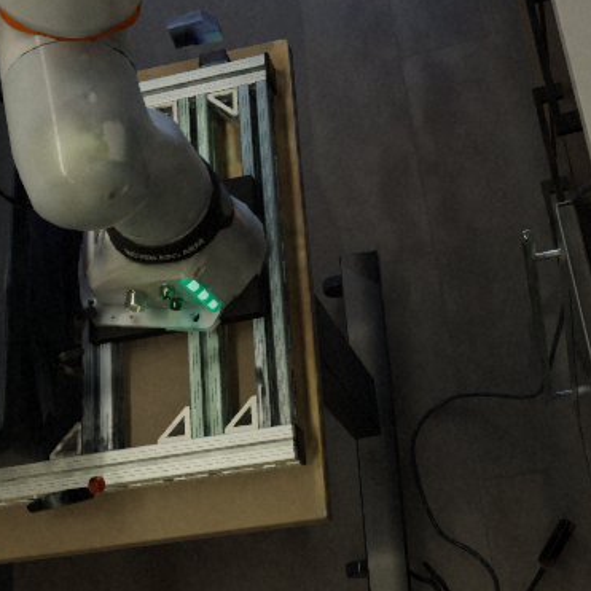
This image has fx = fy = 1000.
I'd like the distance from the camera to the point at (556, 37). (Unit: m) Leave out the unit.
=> 1.35
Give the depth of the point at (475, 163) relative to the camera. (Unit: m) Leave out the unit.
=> 2.02
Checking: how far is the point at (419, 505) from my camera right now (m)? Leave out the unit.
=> 1.79
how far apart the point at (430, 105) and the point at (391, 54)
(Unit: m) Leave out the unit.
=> 0.16
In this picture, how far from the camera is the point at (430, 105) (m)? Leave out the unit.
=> 2.10
